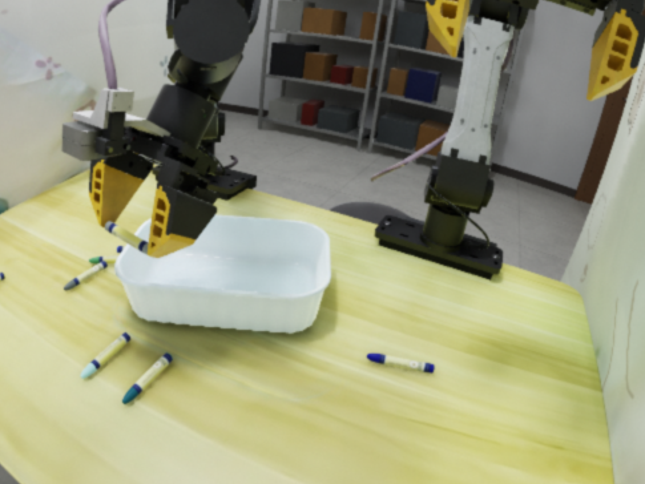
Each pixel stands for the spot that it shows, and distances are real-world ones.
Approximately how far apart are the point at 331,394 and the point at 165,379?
164mm

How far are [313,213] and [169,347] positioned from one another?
368 millimetres

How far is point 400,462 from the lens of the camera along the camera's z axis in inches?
12.44

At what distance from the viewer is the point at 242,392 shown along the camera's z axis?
37.0cm

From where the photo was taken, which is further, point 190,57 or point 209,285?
point 209,285

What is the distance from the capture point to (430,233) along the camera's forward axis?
59.2 centimetres

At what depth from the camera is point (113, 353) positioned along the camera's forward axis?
38.3cm

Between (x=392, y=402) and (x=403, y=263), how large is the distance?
0.257 metres

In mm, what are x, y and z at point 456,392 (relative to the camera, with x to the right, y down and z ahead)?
(136, 154, 388)

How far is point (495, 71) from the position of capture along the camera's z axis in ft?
1.553

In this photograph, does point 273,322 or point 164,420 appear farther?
point 273,322

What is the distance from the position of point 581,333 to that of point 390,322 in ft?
0.912

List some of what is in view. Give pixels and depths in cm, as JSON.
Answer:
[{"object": "white plastic storage box", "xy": [188, 283], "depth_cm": 50.1}, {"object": "dark teal crayon", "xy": [153, 374], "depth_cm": 36.5}, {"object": "dark blue crayon", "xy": [396, 363], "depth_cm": 41.0}, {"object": "light blue crayon", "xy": [113, 350], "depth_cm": 38.4}]

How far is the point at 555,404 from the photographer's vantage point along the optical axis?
374 millimetres

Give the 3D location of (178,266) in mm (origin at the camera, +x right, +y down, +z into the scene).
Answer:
(-191, 31, 529)

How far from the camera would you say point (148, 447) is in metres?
0.303

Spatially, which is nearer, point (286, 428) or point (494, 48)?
point (286, 428)

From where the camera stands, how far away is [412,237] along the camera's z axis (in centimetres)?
61.6
